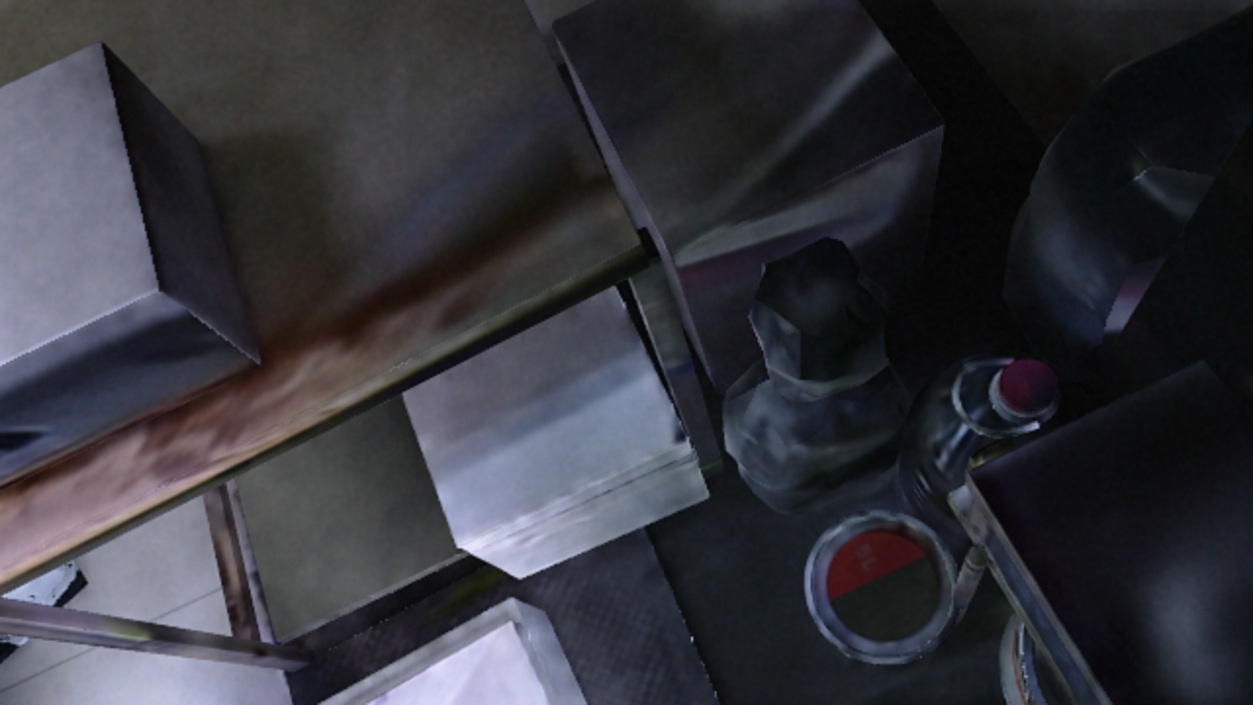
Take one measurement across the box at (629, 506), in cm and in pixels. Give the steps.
Actual size ≈ 30.7 cm
Edges: (497, 567), (702, 473)
Size in the image = √((702 - 497)² + (567 - 473)²) = 226 px
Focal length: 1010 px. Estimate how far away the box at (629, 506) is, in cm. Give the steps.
Distance = focal length × actual size / size in the image = 1010 × 30.7 / 226 = 137.2 cm
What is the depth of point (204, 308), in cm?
90.1
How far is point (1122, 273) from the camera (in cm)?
123.0
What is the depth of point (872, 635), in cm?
137.2
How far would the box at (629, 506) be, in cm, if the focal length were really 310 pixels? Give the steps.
Distance = focal length × actual size / size in the image = 310 × 30.7 / 226 = 42.1 cm
